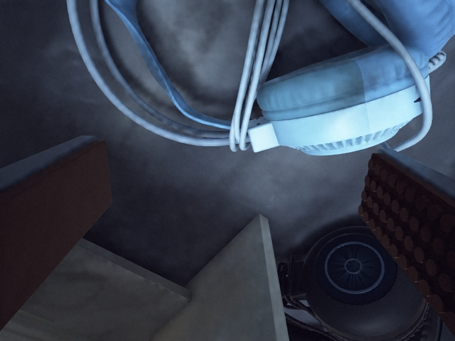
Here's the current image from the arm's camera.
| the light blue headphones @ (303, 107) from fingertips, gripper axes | 1 inch right, 0 inches up, 3 inches forward |
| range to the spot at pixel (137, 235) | 13 inches |
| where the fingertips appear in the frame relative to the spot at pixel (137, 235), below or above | Above |
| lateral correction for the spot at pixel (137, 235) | 4 inches left |
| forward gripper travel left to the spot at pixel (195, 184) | 7 inches |
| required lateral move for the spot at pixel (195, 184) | Left |
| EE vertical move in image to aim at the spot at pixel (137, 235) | Down |
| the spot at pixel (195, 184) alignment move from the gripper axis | 2 inches left, 3 inches down |
